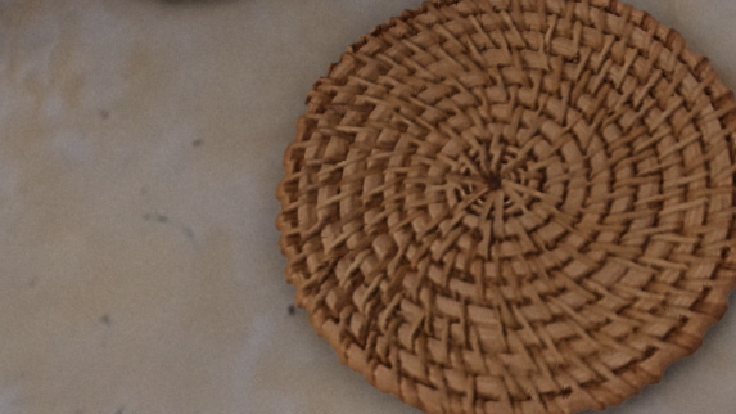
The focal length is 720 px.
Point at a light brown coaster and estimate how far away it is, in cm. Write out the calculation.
Location: (528, 130)
Edge pixels: (299, 115), (730, 292)
Apparent size = √((730 - 299)² + (292 - 115)²) = 466 px
Physical size ≈ 10.5 cm
Distance from the camera = focal length × physical size / apparent size = 720 × 10.5 / 466 = 16.2 cm
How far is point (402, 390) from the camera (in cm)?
15.1
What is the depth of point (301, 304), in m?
0.160
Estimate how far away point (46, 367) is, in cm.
17.2
